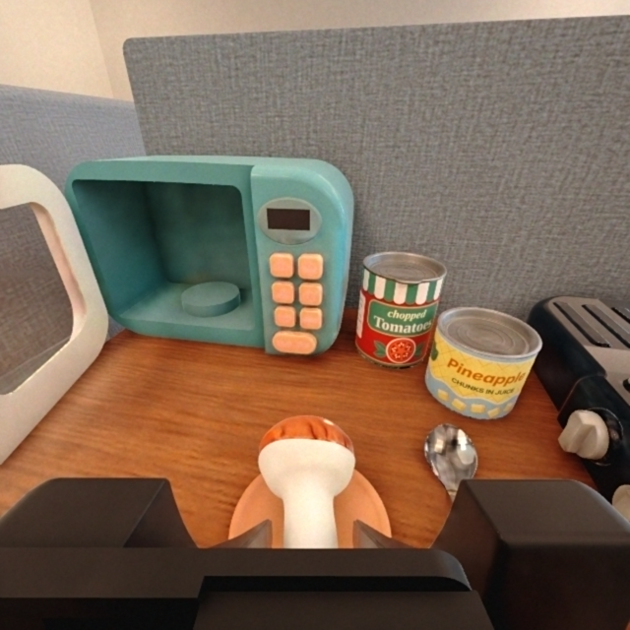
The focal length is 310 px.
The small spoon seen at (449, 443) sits 198 mm from the camera.
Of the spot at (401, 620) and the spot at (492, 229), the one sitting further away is the spot at (492, 229).
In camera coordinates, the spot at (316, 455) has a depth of 141 mm.
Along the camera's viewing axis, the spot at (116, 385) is 251 mm out.
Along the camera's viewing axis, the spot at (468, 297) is 339 mm out.
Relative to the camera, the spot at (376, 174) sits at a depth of 299 mm.
